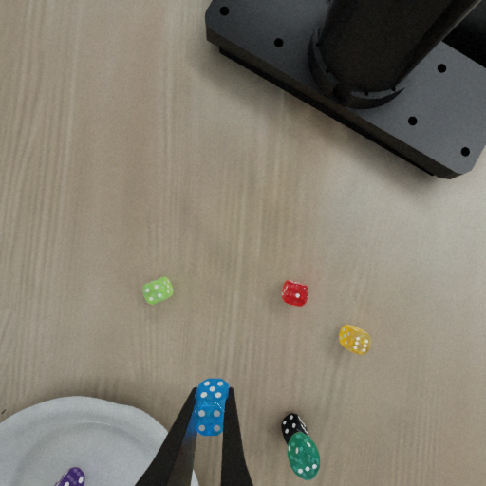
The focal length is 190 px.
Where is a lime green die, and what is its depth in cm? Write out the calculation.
Location: (157, 295)
Edges: (153, 280), (161, 300)
Apparent span = √((161 - 153)² + (300 - 280)²) = 22 px
Physical span ≈ 1.4 cm
Depth = focal length · physical span / apparent span = 190 · 1.4 / 22 = 12.1 cm
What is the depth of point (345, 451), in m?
0.135
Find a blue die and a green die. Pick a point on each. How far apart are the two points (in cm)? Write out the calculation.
Blue die: at (208, 394), depth ≈ 7.7 cm
Green die: at (301, 463), depth ≈ 10.6 cm
Offset across the image ≈ 7.8 cm
Depth offset = 10.6 - 7.7 = 2.9 cm
Total distance = √(offset across the image² + depth offset²) = √(7.8² + 2.9²) = 8.3 cm
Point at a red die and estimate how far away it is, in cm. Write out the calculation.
Location: (289, 292)
Edges: (282, 290), (307, 296)
Apparent span = √((307 - 282)² + (296 - 290)²) = 26 px
Physical span ≈ 1.7 cm
Depth = focal length · physical span / apparent span = 190 · 1.7 / 26 = 12.4 cm
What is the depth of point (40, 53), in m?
0.132
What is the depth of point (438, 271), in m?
0.137
